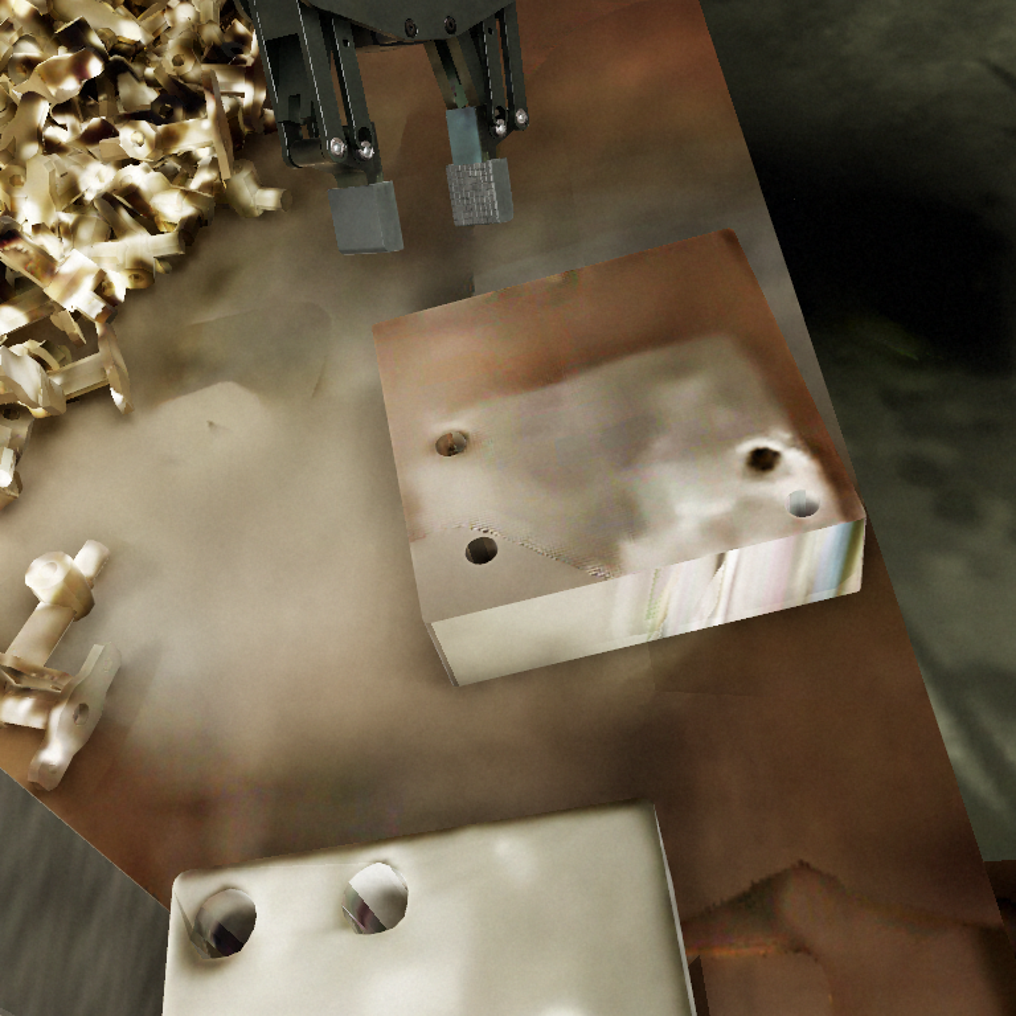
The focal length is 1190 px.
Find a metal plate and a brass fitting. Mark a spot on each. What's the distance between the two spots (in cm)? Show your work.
Metal plate: pixel (655, 504), depth ≈ 30.5 cm
Brass fitting: pixel (65, 588), depth ≈ 34.8 cm
Gap in the image plane ≈ 16.9 cm
Depth gap = 34.8 − 30.5 = 4.3 cm
Total distance = √(gap in the image plane² + depth gap²) = √(16.9² + 4.3²) = 17.4 cm
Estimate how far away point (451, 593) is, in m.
0.300
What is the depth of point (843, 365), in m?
1.416
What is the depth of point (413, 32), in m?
0.314
